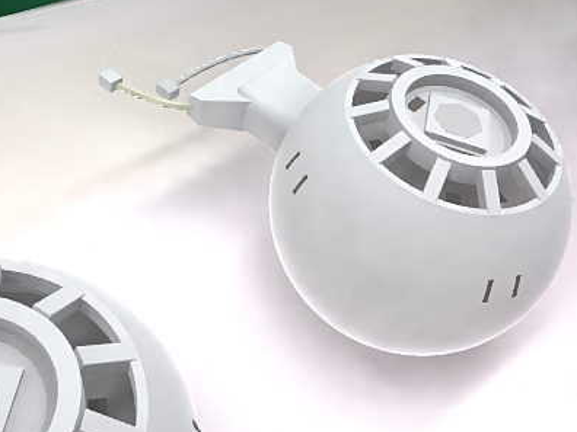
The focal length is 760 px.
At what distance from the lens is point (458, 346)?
0.154m

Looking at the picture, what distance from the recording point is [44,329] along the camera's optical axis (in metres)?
0.101

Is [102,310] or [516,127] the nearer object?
[102,310]

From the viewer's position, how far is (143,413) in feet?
0.329

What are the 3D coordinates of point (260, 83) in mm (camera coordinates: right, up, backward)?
(-6, 30, -174)

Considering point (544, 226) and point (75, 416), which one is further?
point (544, 226)

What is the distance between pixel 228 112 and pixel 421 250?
6.0 centimetres

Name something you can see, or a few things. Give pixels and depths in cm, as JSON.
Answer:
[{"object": "white housing", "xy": [399, 163], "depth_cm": 15.8}]

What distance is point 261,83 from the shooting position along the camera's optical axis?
174 mm

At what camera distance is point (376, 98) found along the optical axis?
0.557ft

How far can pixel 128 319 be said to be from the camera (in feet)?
0.364

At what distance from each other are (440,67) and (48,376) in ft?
0.319

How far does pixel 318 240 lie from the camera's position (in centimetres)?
14.6

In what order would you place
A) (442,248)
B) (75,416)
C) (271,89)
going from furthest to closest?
1. (271,89)
2. (442,248)
3. (75,416)

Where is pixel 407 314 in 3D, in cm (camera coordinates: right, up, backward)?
(2.2, -1.8, -14.4)

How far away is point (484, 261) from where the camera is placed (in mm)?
138
